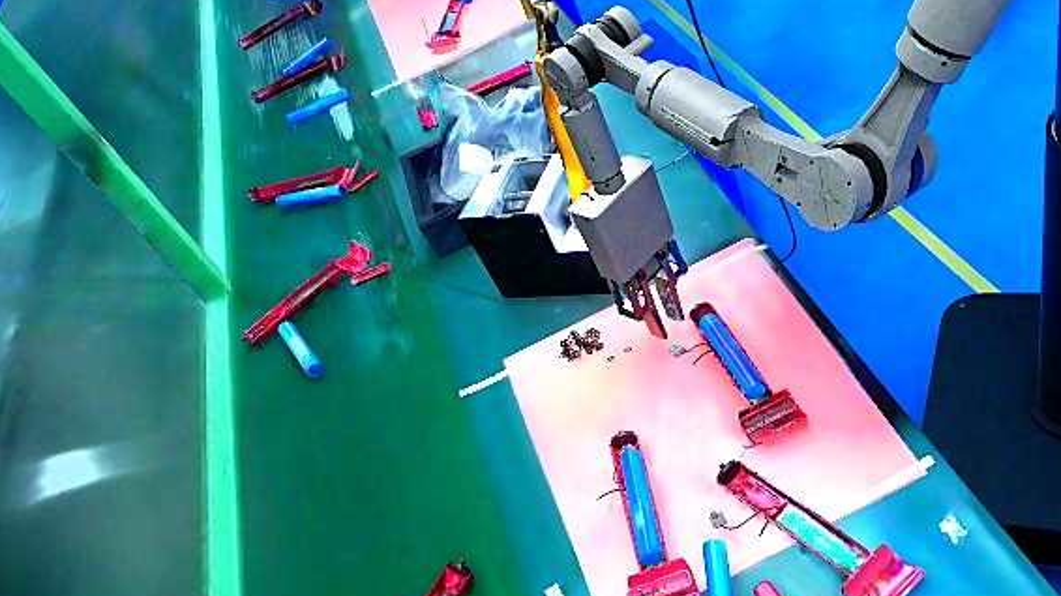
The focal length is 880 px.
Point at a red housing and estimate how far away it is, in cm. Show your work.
Position in the image: (280, 313)
Edge pixels: (251, 344), (365, 249)
Size in the image = sqrt((365 - 251)^2 + (344 - 249)^2) = 148 px
Real size: about 23.7 cm
Depth = focal length * real size / size in the image = 880 * 23.7 / 148 = 140.9 cm
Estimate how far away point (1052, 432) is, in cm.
149.4
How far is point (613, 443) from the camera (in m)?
1.02
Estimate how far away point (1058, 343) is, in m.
1.36
